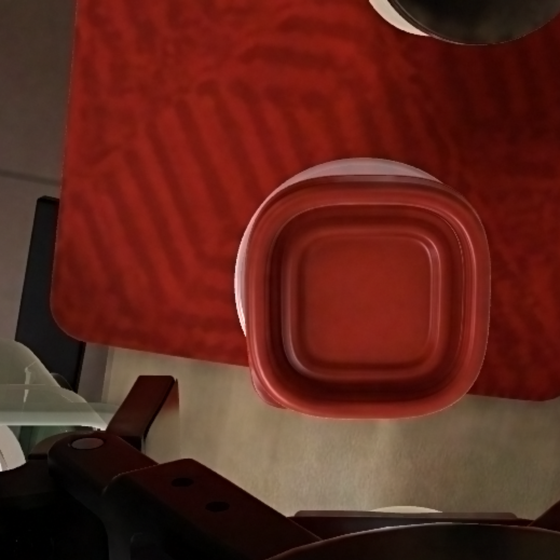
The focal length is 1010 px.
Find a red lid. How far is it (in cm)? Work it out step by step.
Location: (363, 345)
Opposite edges: (367, 173), (367, 419)
Span in the image = 419 - 173 = 246 px
Real span ~ 6.8 cm
Distance = focal length * real span / span in the image = 1010 * 6.8 / 246 = 27.9 cm
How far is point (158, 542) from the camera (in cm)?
12.1
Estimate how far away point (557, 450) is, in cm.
36.3
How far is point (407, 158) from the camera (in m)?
0.334
